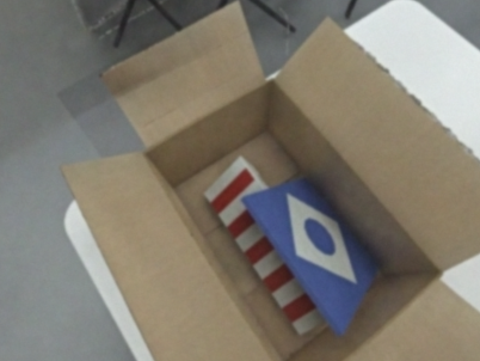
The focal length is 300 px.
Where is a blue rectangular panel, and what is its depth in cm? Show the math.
Pixel: (319, 268)
Edges: (275, 186), (359, 303)
Span in pixels = sqrt((359 - 275)**2 + (303 - 186)**2) = 144 px
Physical span ~ 12.5 cm
Depth = focal length * physical span / span in pixels = 300 * 12.5 / 144 = 26.0 cm
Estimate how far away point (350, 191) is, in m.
0.278
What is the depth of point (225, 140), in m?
0.327
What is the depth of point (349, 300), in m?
0.244
